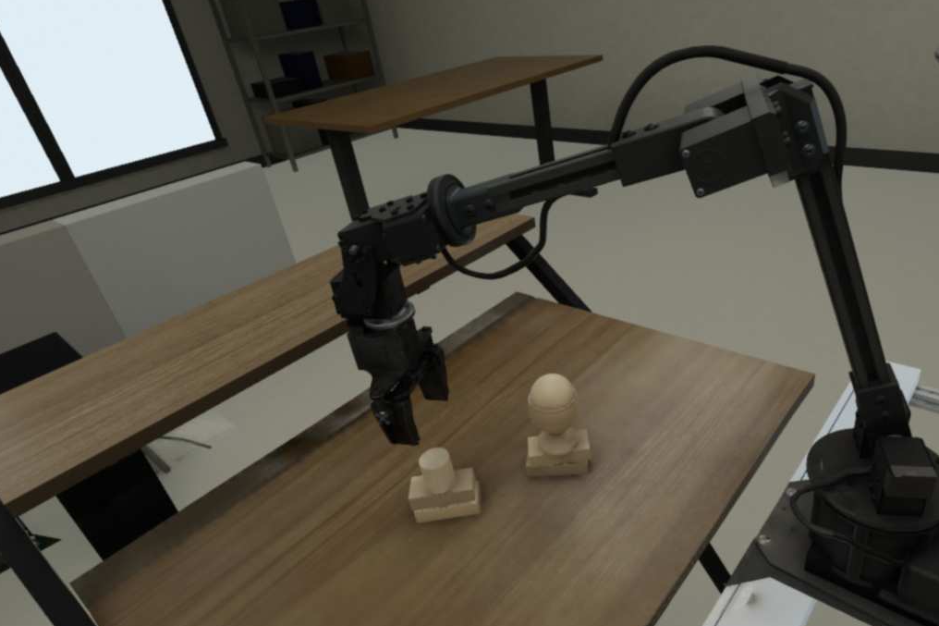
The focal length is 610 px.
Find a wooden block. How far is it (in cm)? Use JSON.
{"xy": [579, 456], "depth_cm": 60.1}
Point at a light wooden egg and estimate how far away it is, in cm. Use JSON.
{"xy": [559, 395], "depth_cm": 56.1}
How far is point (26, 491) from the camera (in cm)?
47.1
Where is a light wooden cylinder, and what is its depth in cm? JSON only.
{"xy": [433, 464], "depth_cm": 55.4}
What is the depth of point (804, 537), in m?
0.525
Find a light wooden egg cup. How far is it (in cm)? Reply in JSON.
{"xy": [555, 444], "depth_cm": 59.4}
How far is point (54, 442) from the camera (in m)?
0.523
